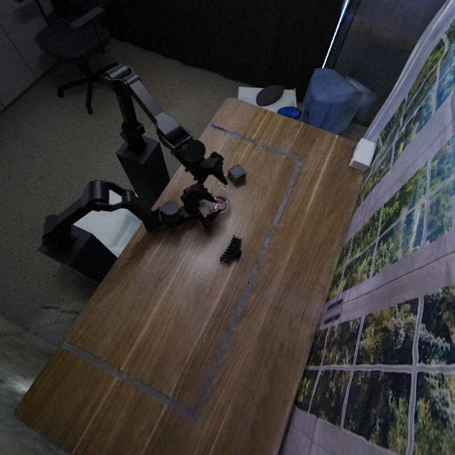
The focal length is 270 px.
> If I'm looking through this camera, how far away is the white box? Tell me briefly.
The white box sits about 116.8cm away.
> In the real world, how wide is the dark grey block? Tell me briefly.
7.2cm
> Tell me if the white box would slide into a 20cm opening without touching the sides.
Yes
